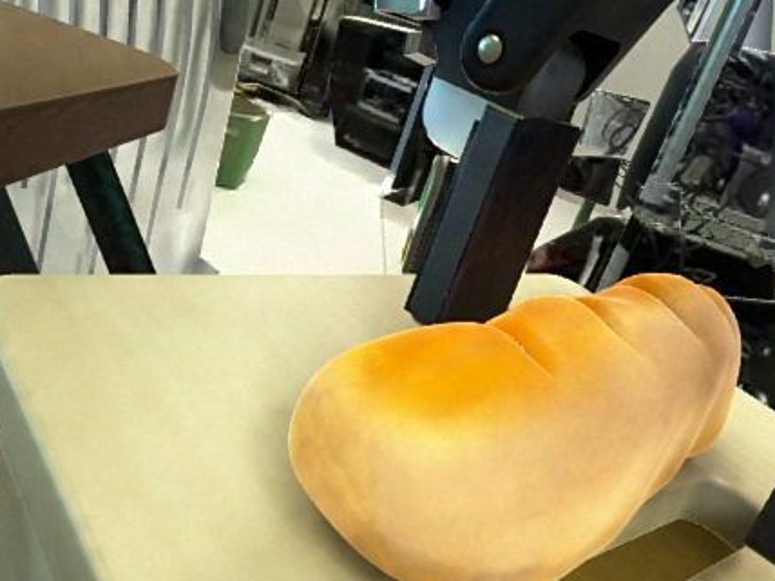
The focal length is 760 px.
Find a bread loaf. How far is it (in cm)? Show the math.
Position in the image: (649, 366)
Opposite edges: (495, 318), (561, 577)
Apparent size = √((561 - 495)² + (577 - 318)²) = 267 px
Real size ≈ 3.2 cm
Distance from the camera = focal length × real size / apparent size = 760 × 3.2 / 267 = 9.1 cm
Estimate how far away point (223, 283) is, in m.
0.134
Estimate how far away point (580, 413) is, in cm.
7.9
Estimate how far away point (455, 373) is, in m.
0.079
